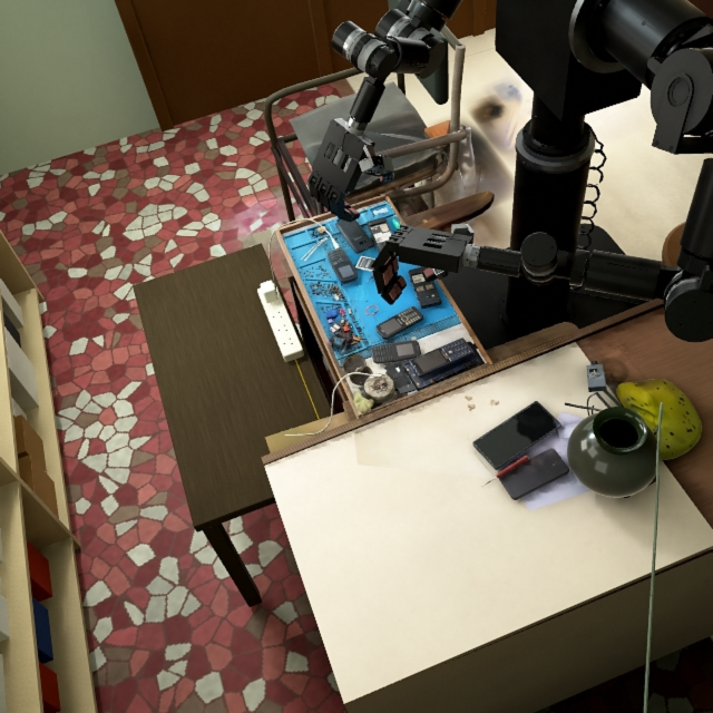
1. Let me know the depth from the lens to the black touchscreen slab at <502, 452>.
roughly 1.55 m
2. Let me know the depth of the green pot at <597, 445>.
roughly 1.41 m
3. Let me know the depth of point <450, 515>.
roughly 1.50 m
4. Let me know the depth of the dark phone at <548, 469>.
roughly 1.52 m
